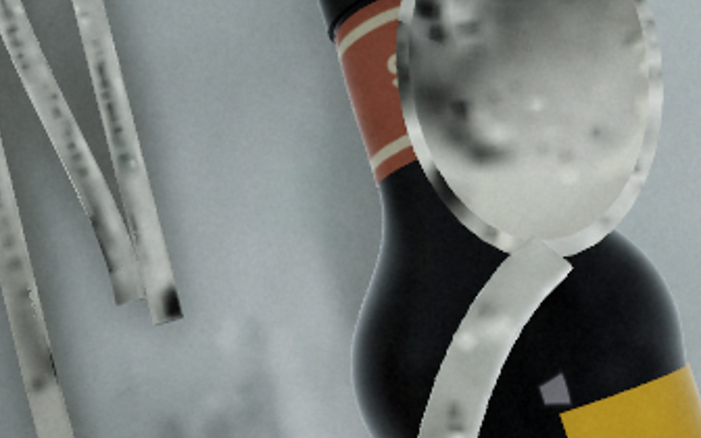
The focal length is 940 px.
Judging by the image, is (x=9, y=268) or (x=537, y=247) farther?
(x=9, y=268)

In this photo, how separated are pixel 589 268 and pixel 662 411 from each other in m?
0.026

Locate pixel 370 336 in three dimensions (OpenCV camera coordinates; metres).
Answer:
(0.004, 0.021, 0.165)

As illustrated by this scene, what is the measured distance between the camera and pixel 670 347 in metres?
0.157

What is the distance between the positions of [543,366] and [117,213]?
4.14 inches

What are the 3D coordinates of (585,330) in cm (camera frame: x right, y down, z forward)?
(3.7, 1.8, 14.8)

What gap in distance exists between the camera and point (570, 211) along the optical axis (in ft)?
0.379

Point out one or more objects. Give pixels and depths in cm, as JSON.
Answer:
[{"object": "steel spoon", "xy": [503, 107], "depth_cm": 12.0}]

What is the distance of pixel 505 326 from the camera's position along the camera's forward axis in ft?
0.355

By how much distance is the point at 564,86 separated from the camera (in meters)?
0.119

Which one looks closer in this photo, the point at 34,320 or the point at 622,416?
the point at 622,416

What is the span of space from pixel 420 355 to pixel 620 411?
0.109 feet

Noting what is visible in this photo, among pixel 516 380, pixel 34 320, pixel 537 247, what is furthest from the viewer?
pixel 34 320

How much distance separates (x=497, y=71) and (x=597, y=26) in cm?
1.4

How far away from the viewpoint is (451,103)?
0.120 metres

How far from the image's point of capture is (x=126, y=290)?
0.207 meters

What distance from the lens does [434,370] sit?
152 mm

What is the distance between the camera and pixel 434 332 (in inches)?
6.03
